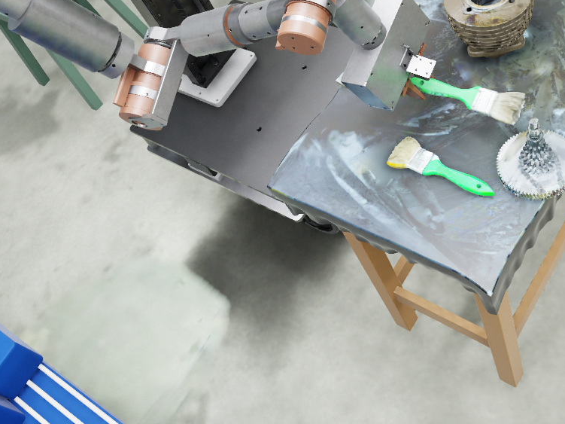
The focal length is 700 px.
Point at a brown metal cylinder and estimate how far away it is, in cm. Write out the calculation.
Location: (492, 27)
Opposite edges: (445, 9), (532, 9)
Apparent size = 532 − 445 = 87 px
Actual size ≈ 12.7 cm
Distance = focal length × actual size ÷ apparent size = 700 × 12.7 ÷ 87 = 102.2 cm
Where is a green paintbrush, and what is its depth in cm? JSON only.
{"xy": [490, 107], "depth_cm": 98.9}
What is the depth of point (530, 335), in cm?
157.0
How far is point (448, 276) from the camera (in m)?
1.00
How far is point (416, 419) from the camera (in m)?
1.56
